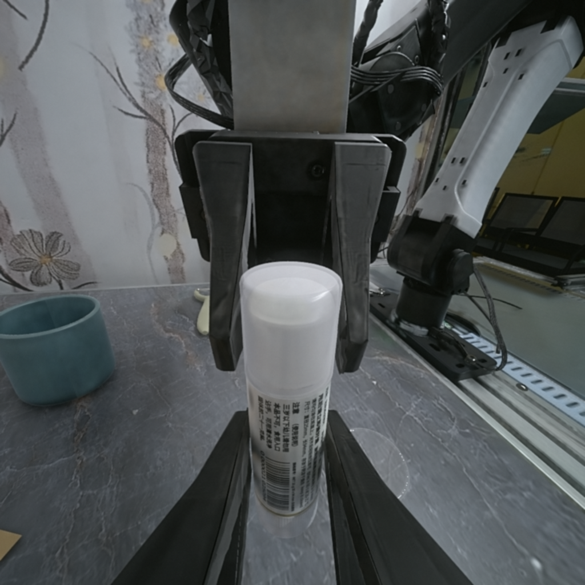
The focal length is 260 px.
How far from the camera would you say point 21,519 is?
0.154 m

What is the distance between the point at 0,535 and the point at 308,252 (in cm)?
23.5

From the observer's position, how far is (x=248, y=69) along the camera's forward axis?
0.096m

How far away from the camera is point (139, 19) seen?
379 millimetres

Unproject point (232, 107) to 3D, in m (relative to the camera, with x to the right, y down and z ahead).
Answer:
(-0.033, -0.102, 0.141)

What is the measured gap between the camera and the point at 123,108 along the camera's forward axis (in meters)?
0.414

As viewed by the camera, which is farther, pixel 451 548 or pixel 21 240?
pixel 21 240

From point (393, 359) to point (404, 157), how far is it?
26.0 centimetres

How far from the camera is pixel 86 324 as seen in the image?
221 mm

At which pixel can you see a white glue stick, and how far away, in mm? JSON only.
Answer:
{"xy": [291, 436], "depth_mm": 69}

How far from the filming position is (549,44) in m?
0.235

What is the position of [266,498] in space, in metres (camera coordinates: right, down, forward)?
(-0.009, 0.068, 0.085)

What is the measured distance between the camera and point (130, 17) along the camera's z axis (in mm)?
376

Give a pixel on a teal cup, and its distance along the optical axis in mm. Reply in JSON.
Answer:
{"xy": [40, 367], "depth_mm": 205}

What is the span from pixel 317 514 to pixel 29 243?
60.0cm

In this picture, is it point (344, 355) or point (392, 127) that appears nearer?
point (344, 355)

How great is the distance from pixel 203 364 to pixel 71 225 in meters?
0.395

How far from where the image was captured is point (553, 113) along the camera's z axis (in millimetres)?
579

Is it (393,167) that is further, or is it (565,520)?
(565,520)
